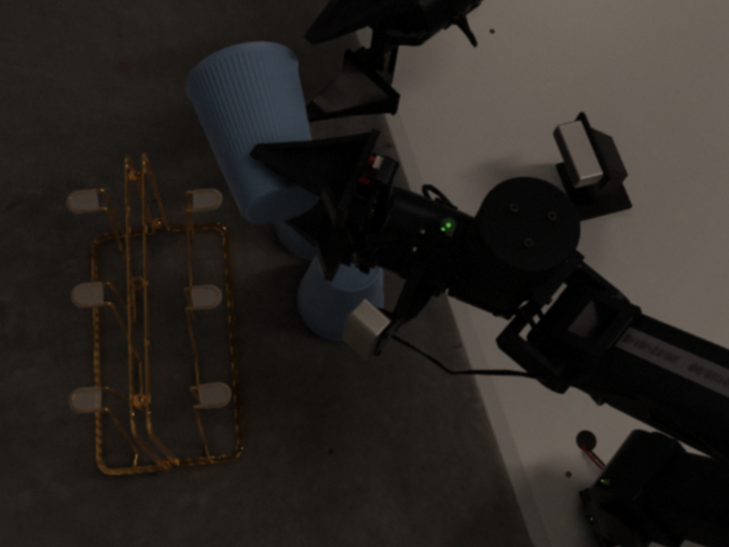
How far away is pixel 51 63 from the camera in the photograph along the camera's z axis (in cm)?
94.3

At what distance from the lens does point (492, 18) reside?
1008 mm

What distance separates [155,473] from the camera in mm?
818

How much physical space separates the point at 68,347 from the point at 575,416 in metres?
0.48

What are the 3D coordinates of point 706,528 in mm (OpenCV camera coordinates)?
(236, 176, 642)

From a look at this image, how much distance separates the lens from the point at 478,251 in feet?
1.84

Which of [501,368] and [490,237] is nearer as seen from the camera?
[490,237]

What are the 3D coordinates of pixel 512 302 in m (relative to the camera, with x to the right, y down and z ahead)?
(0.095, 0.019, 0.594)

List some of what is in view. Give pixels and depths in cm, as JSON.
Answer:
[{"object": "gold wire cup holder", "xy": [79, 396], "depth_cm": 69.0}]

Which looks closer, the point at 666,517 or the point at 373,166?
the point at 373,166

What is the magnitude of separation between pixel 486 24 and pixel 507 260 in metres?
0.54

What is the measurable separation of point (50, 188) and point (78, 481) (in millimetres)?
287

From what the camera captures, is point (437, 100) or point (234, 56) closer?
point (234, 56)

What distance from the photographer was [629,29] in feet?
3.34

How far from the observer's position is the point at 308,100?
95.9cm

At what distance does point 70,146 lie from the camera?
0.91 metres

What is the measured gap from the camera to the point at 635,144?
0.97 m

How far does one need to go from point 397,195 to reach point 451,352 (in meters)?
0.30
